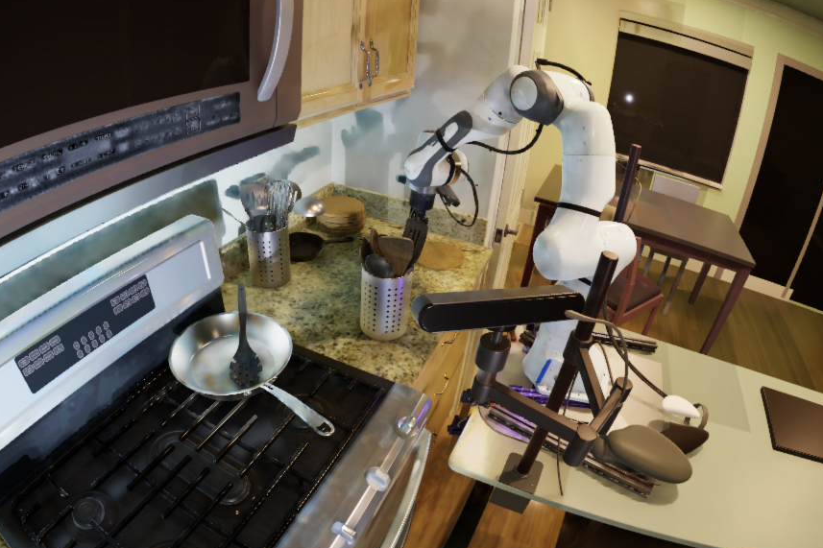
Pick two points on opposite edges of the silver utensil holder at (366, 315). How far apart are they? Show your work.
Real size ≈ 11.6 cm
Opposite edges: (361, 301), (410, 303)
Apparent size = sqrt((410 - 361)^2 + (303 - 301)^2) = 49 px
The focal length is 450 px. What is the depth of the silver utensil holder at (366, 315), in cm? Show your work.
Distance = focal length * real size / apparent size = 450 * 11.6 / 49 = 106.5 cm
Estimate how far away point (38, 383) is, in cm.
62.3
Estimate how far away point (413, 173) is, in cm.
112.3
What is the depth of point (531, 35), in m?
1.272
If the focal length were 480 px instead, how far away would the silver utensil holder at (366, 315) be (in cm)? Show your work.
Distance = focal length * real size / apparent size = 480 * 11.6 / 49 = 113.6 cm
